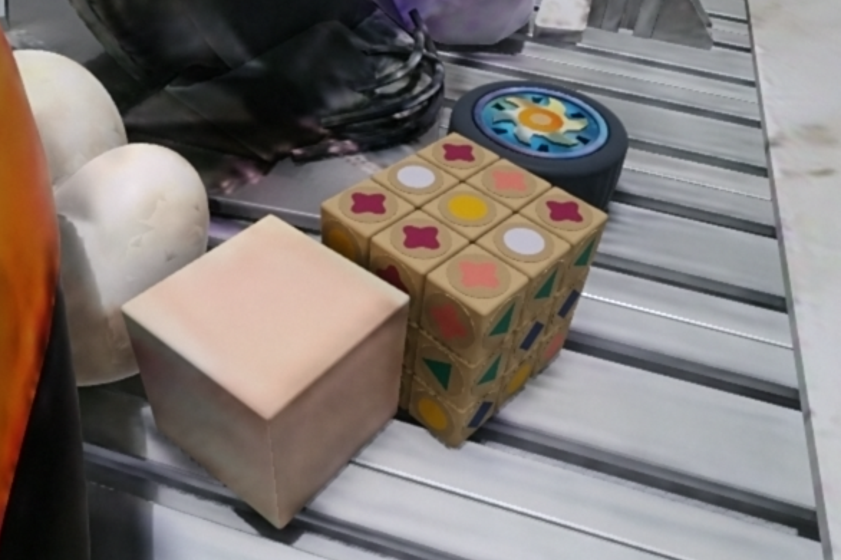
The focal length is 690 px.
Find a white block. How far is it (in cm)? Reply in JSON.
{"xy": [556, 13], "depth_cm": 38.8}
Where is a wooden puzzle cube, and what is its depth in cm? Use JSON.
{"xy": [498, 243], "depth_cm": 17.1}
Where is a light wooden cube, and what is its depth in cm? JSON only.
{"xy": [251, 388], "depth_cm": 14.2}
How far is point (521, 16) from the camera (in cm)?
36.9
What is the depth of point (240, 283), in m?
0.16
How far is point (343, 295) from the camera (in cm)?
16.4
